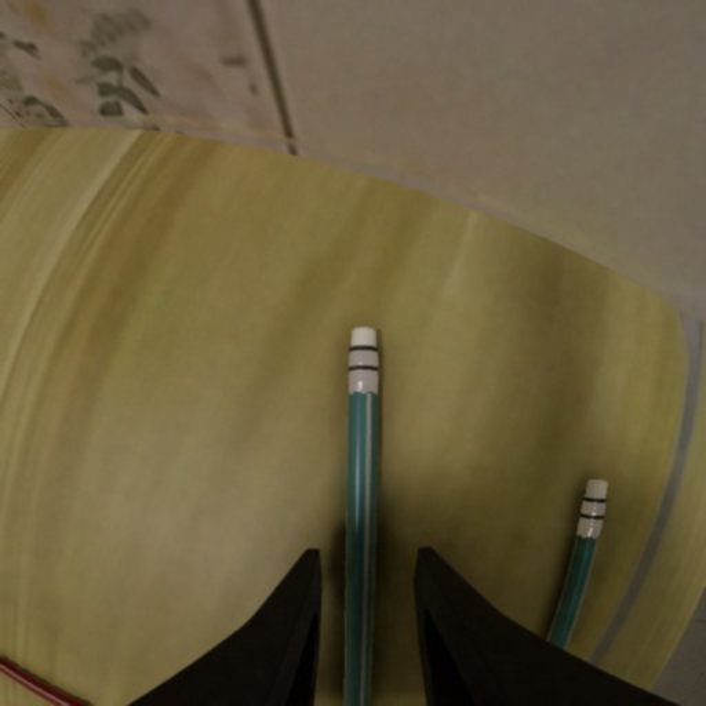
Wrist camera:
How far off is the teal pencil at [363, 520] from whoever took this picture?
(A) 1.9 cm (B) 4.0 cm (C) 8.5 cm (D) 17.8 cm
(C)
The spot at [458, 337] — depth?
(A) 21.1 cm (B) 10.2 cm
(B)
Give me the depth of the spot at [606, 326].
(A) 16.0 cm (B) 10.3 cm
(B)
